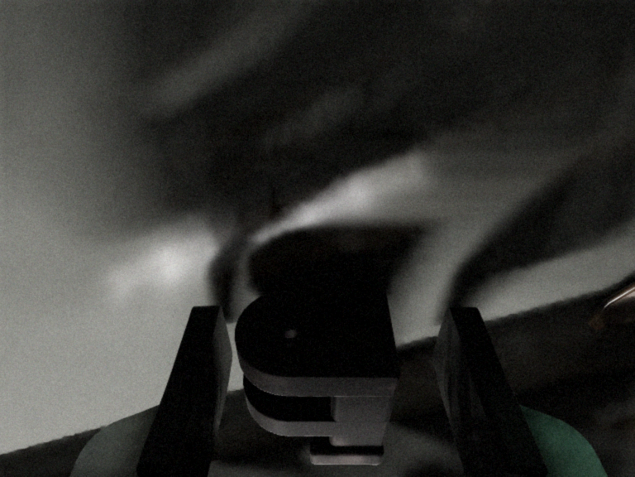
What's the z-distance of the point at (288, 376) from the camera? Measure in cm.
Roughly 8.0 centimetres.

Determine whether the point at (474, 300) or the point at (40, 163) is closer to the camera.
The point at (40, 163).

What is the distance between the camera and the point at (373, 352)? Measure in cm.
Roughly 8.4 centimetres.

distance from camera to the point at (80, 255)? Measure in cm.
Roughly 9.3 centimetres.

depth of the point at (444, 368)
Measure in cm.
Roughly 9.5 centimetres.

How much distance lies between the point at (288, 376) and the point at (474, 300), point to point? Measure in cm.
Roughly 5.2 centimetres.

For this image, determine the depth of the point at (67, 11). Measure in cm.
Roughly 6.1 centimetres.

